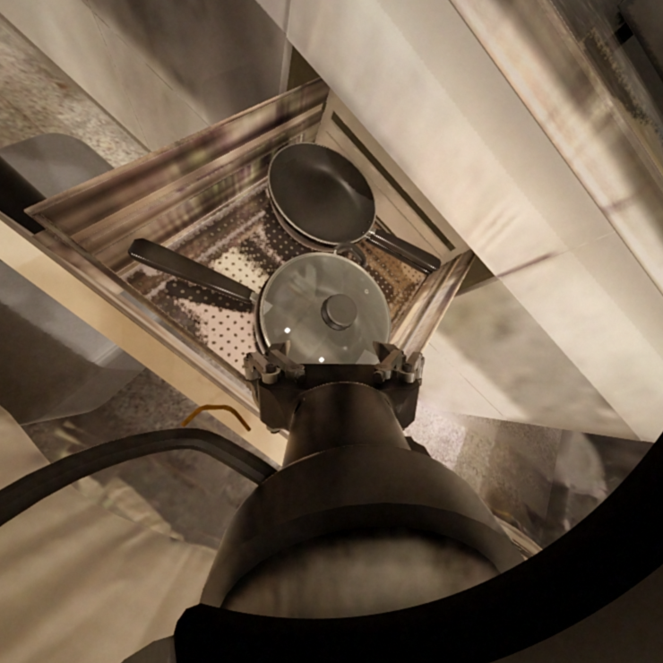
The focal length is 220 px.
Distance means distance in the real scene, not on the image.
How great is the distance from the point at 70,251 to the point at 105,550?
0.311 meters

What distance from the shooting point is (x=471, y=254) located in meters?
0.415

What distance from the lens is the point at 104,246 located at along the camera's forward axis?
0.269m

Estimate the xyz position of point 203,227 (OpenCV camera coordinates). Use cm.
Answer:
(-21.6, -17.9, 37.8)

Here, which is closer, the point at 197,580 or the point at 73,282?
the point at 73,282

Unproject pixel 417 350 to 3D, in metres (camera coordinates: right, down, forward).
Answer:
(0.132, 0.029, 0.322)

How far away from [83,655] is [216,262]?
429 millimetres

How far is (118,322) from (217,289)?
161 mm

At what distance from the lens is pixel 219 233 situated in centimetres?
38.6

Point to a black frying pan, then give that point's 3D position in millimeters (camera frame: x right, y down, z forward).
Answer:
(313, 206), at (-33, -249, 435)

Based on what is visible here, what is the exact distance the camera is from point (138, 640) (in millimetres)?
195

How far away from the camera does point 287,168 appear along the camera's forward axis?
0.420 metres

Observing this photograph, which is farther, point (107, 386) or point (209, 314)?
point (107, 386)

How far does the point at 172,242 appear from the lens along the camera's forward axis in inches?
13.99

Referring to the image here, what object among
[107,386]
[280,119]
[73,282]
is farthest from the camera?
[107,386]

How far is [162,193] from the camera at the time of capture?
0.943 ft

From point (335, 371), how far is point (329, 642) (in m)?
0.125

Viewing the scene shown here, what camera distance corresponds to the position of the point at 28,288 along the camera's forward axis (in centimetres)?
44.0
